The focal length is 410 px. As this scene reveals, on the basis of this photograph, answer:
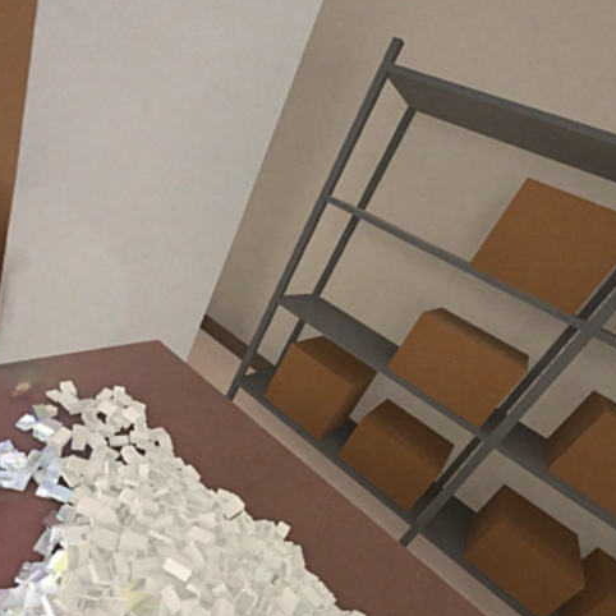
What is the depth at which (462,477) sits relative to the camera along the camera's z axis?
1.632 metres

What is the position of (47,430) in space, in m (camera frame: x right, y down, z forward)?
(-0.376, 0.187, 0.526)

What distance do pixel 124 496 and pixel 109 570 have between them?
9.5 centimetres

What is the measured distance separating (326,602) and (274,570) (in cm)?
8.1

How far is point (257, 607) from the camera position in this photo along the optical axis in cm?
38.2

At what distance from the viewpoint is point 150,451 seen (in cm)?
58.0

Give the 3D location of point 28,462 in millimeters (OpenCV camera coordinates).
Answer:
(-372, 215, 475)

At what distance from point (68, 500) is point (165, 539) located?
158mm

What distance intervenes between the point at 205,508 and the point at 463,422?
137.1 centimetres

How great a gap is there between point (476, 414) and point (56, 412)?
150.1 cm

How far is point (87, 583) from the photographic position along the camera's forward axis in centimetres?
33.4

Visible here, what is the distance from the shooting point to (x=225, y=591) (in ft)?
1.158

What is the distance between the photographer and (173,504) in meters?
0.467

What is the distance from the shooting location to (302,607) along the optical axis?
0.419 m

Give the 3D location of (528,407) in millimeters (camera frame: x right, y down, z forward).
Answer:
(767, 399, 1541)

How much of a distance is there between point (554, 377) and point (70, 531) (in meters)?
1.561

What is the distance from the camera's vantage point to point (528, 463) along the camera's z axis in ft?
5.064

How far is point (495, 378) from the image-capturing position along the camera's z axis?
1609 millimetres
